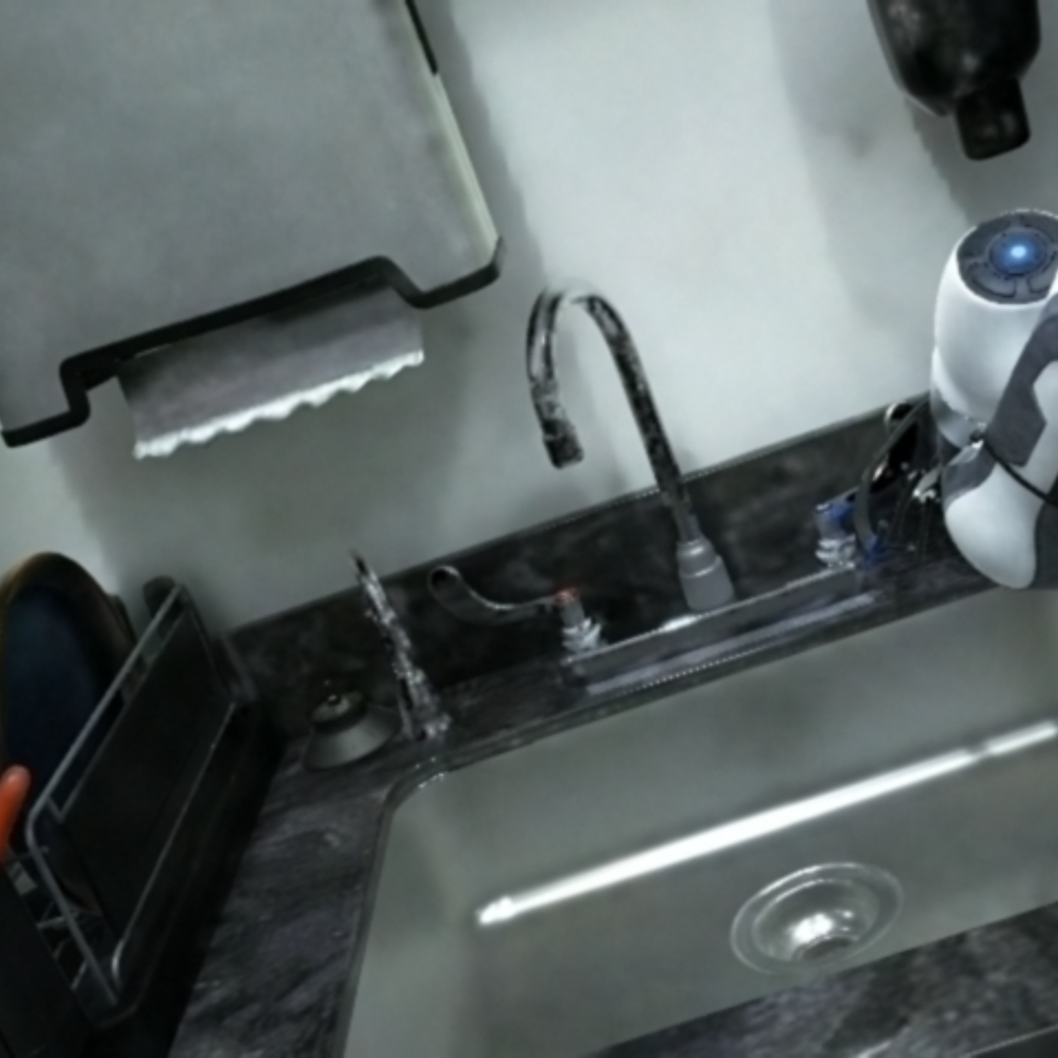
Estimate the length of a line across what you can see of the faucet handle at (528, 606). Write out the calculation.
True size ≈ 12.0 cm
Edge pixels: (430, 589), (583, 616)
Apparent size = sqrt((583 - 430)^2 + (616 - 589)^2) = 155 px
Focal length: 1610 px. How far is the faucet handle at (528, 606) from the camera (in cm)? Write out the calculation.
Depth = focal length * true size / apparent size = 1610 * 12.0 / 155 = 124.6 cm
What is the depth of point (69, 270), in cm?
98.9
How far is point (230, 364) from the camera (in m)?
1.052
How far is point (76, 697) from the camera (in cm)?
104.3
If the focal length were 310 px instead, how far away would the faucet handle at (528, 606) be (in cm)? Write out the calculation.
Depth = focal length * true size / apparent size = 310 * 12.0 / 155 = 24.0 cm
